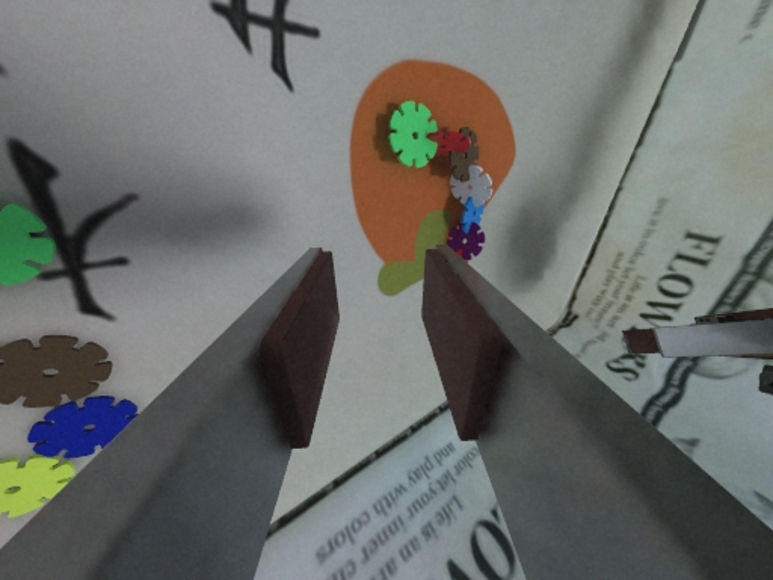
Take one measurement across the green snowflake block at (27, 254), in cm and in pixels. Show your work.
True size ≈ 2.4 cm
Edge pixels: (27, 210), (27, 279)
Size in the image = 279 - 210 = 69 px
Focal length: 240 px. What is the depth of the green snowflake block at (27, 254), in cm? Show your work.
Distance = focal length × true size / size in the image = 240 × 2.4 / 69 = 8.3 cm
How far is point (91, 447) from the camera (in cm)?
11.6
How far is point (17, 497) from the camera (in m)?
0.107
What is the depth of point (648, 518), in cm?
1.5
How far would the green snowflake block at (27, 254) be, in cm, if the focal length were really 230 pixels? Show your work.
Distance = focal length × true size / size in the image = 230 × 2.4 / 69 = 8.0 cm
